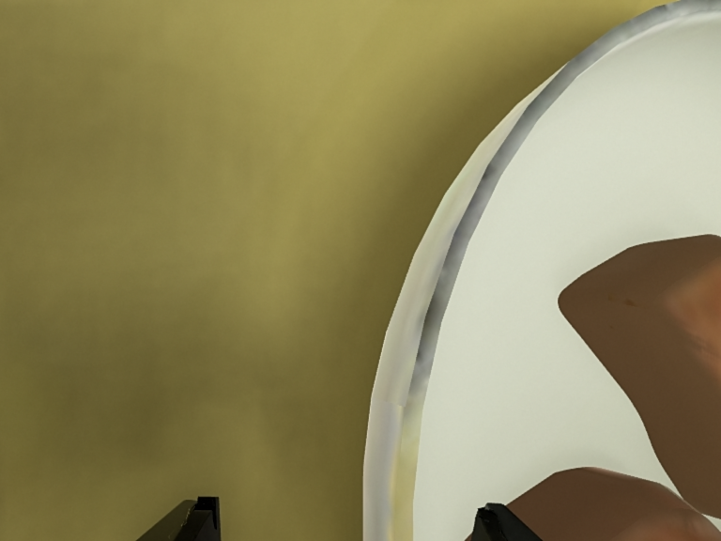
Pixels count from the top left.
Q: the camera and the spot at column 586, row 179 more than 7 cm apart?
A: Yes
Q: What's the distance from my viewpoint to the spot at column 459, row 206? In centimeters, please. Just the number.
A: 10.1
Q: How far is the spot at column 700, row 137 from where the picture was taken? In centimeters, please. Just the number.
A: 16.7
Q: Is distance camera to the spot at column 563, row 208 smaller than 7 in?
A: Yes
